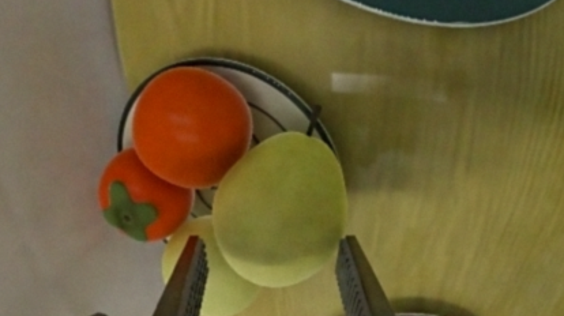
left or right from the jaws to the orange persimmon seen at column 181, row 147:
left
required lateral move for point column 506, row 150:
right
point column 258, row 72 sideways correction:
8 millimetres left
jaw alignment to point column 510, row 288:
194 millimetres right; 59 millimetres down
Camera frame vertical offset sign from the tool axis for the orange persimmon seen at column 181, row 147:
up
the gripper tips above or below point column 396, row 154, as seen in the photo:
below
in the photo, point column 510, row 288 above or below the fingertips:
below
